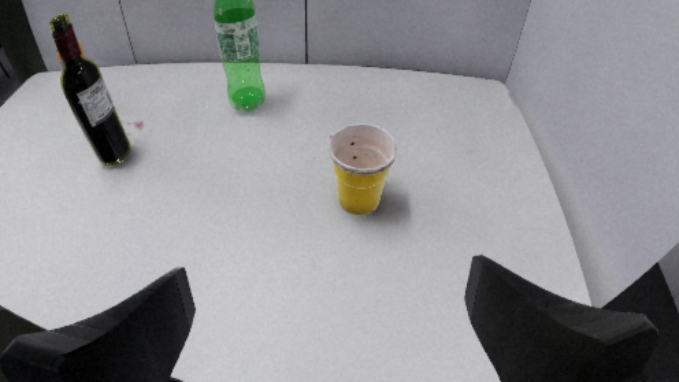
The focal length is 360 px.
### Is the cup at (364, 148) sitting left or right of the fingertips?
Right

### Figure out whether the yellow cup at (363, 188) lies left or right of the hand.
Right

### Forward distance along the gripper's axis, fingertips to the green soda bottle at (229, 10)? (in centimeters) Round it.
About 37 cm

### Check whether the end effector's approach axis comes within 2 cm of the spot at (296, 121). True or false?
False

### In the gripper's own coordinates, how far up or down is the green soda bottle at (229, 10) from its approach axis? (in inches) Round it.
6 in up

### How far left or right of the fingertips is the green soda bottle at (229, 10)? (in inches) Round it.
5 in to the left

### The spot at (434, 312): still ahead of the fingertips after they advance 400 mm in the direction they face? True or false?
False

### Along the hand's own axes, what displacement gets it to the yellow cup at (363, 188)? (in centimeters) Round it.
4 cm to the right, then 5 cm down, then 25 cm forward

